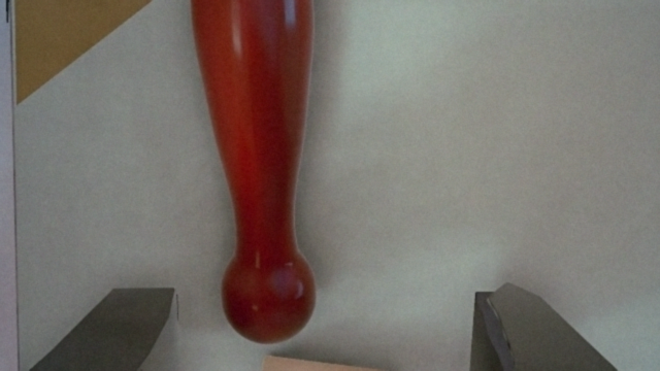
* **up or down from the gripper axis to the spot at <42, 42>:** Up
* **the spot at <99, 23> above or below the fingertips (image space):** Above
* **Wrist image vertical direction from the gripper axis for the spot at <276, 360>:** Down
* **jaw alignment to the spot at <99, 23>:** Left: 3.8 cm; up: 5.3 cm
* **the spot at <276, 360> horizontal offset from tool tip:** Left: 1.0 cm
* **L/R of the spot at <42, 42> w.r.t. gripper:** Left
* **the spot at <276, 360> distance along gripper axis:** 0.9 cm
